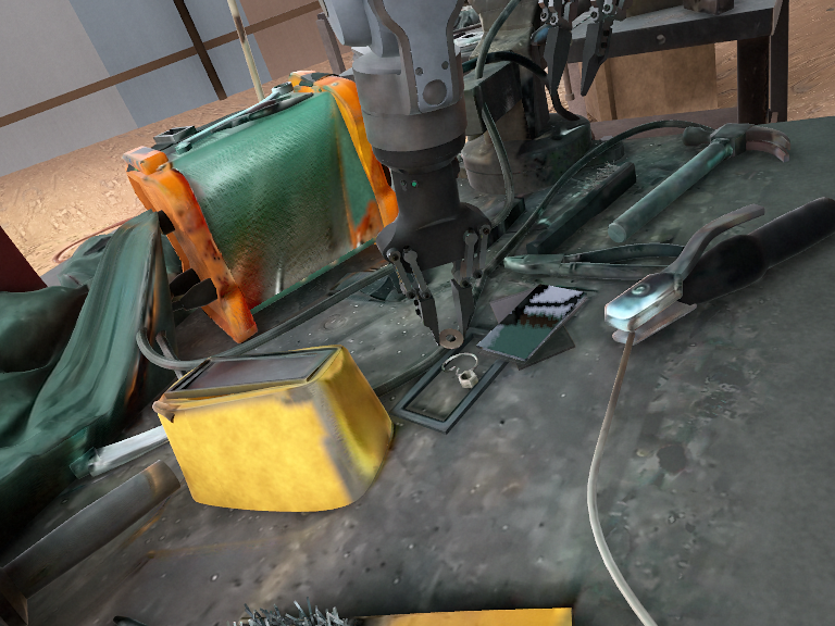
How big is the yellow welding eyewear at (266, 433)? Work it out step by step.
True span ≈ 16.8 cm
Edges: (170, 443), (391, 421)
Span in pixels = √((391 - 170)² + (443 - 421)²) = 222 px
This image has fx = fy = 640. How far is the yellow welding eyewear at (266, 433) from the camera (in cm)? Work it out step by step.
Distance = focal length · true span / span in pixels = 640 · 16.8 / 222 = 48.4 cm
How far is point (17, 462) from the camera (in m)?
0.536
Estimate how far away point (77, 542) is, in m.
0.442
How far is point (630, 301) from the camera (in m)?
0.514
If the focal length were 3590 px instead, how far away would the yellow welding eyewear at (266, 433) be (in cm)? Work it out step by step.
Distance = focal length · true span / span in pixels = 3590 · 16.8 / 222 = 271.7 cm
